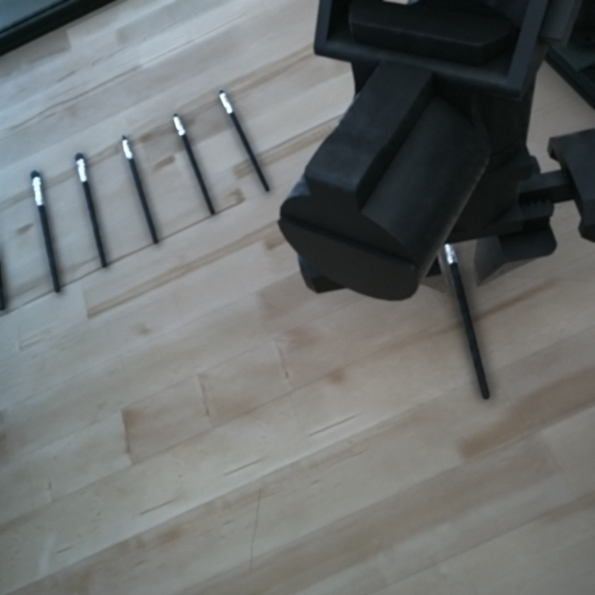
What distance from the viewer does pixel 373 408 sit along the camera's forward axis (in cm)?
38.5

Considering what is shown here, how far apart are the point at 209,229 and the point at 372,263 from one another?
0.308m

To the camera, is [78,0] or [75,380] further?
[78,0]

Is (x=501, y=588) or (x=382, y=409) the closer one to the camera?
(x=501, y=588)

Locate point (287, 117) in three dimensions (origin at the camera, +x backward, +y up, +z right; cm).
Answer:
(-52.8, 16.3, -0.9)

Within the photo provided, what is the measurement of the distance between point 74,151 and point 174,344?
0.257m

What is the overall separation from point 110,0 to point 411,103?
0.627 meters

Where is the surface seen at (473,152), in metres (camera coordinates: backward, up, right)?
(-0.203, 0.050, 0.061)

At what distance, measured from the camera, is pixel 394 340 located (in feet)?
1.325

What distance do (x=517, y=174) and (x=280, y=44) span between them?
1.285 feet

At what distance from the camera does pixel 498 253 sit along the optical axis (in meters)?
0.331

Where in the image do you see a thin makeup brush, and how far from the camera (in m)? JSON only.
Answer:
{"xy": [265, 185], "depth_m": 0.490}

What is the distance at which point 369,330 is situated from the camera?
1.351 feet

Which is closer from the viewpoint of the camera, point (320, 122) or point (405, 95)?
point (405, 95)

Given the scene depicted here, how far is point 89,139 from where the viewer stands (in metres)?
0.581

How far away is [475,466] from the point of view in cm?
35.4

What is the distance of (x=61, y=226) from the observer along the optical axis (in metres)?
0.534

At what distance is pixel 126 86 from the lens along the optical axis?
60.6cm
